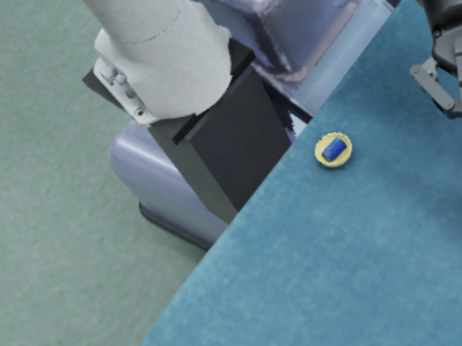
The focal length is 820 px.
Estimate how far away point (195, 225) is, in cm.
164.3
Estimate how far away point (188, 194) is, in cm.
153.6
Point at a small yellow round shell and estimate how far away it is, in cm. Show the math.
Pixel: (319, 152)
Opposite edges: (317, 157), (350, 141)
Size in pixels = √((350 − 317)² + (157 − 141)²) = 37 px
True size ≈ 4.7 cm
Distance = focal length × true size ÷ size in pixels = 820 × 4.7 ÷ 37 = 104.2 cm
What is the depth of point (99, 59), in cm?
121.6
